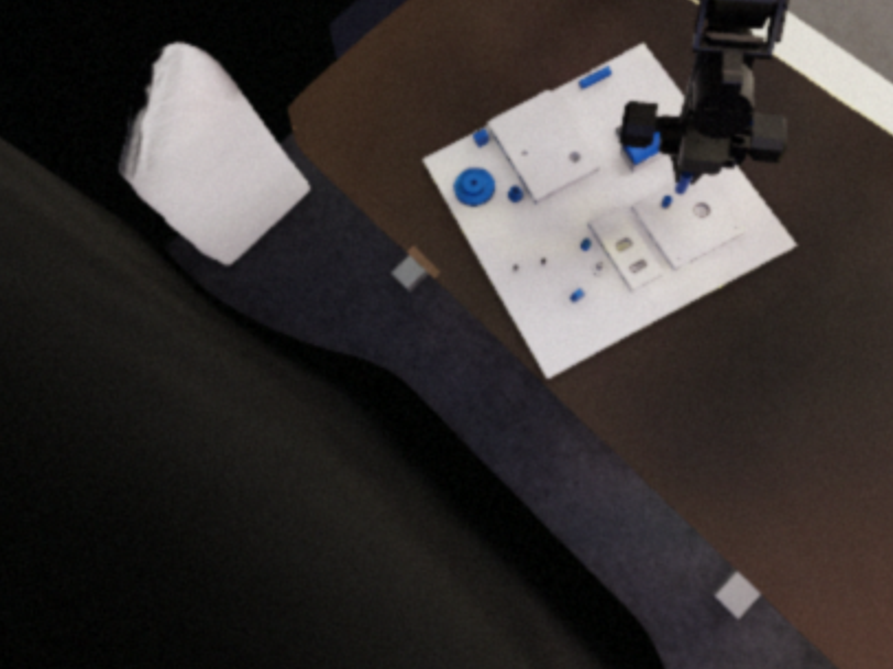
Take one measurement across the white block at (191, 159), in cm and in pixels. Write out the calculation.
Real size ≈ 34.9 cm
Opposite edges: (146, 202), (250, 104)
Apparent size = √((250 − 146)² + (202 − 104)²) = 143 px
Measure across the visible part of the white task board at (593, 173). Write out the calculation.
Real size ≈ 37.8 cm
Opposite edges: (547, 90), (670, 312)
Apparent size = √((670 − 547)² + (312 − 90)²) = 254 px
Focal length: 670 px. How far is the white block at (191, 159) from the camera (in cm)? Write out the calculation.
Depth = focal length × real size ÷ apparent size = 670 × 34.9 ÷ 143 = 163.5 cm
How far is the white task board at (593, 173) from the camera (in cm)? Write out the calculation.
Depth = focal length × real size ÷ apparent size = 670 × 37.8 ÷ 254 = 99.7 cm
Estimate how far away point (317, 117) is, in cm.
107.6
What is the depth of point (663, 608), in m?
1.551
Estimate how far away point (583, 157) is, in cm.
96.7
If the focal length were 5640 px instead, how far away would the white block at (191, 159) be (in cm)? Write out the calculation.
Depth = focal length × real size ÷ apparent size = 5640 × 34.9 ÷ 143 = 1376.5 cm
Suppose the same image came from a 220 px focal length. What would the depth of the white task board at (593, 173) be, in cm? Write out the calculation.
Depth = focal length × real size ÷ apparent size = 220 × 37.8 ÷ 254 = 32.7 cm
